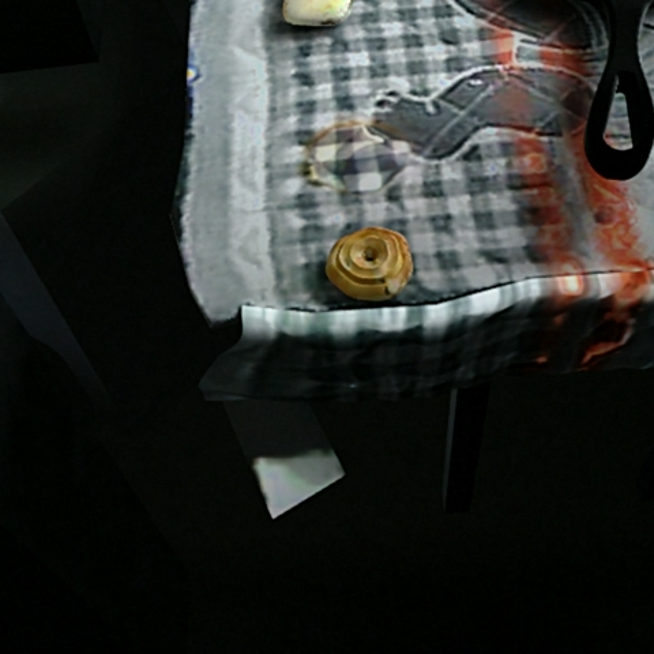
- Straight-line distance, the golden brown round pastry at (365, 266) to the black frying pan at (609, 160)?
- Approximately 11.2cm.
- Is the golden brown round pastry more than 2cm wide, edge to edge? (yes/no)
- Yes.
